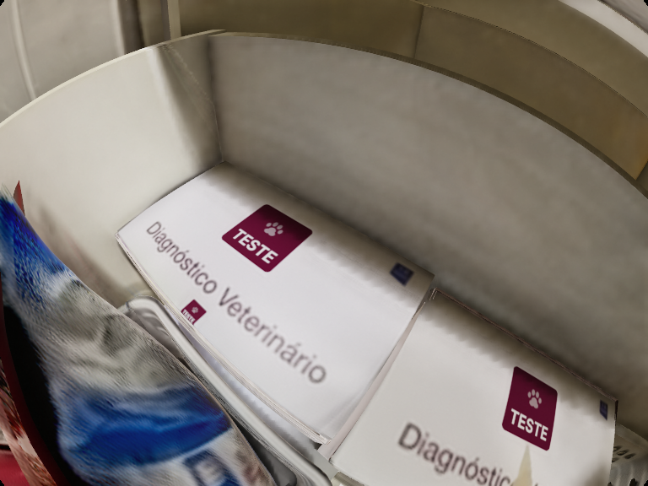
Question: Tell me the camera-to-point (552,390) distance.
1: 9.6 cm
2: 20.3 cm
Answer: 1

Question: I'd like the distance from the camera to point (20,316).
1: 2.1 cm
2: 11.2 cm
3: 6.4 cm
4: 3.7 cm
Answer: 4

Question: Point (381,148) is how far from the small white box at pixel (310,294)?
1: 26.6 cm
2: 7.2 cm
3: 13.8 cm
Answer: 2

